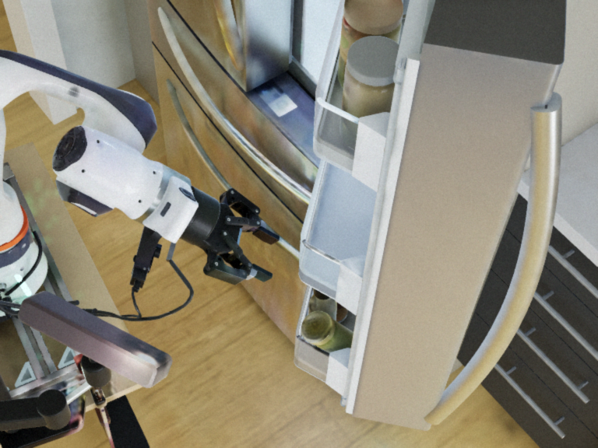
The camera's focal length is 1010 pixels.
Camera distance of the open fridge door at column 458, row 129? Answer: 1.0 meters
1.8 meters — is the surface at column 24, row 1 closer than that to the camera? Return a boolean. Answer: false
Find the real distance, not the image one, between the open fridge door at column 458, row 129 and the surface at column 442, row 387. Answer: 0.6 meters
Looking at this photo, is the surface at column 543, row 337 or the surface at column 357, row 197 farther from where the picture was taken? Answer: the surface at column 543, row 337
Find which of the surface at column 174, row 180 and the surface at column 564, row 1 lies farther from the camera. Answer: the surface at column 174, row 180
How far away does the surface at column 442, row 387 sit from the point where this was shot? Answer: 1.5 meters
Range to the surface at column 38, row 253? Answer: 1.8 meters
